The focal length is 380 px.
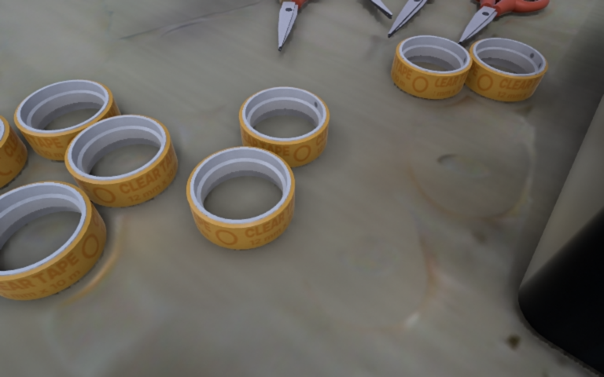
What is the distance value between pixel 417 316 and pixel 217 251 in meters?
0.063

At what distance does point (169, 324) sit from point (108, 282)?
24 mm

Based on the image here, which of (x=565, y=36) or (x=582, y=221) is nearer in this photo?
(x=582, y=221)

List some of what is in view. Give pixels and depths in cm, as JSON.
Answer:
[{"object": "orange tape roll", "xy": [90, 245], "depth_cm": 11.2}]

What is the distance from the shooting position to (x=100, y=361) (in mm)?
98

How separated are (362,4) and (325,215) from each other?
16.4cm

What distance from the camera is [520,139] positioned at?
0.518 ft

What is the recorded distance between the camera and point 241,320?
10.6 centimetres

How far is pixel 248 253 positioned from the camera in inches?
4.72

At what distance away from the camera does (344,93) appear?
175 mm

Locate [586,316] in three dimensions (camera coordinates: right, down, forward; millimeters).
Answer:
(66, 30, 88)

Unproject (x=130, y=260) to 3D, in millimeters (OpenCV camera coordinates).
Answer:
(-53, 22, 117)

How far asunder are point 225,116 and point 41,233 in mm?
79

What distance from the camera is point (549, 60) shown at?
198mm

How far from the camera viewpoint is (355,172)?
0.144 m

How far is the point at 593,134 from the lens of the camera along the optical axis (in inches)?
5.48

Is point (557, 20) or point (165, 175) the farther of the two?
point (557, 20)

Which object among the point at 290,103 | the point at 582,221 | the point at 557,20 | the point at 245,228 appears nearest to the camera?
the point at 582,221
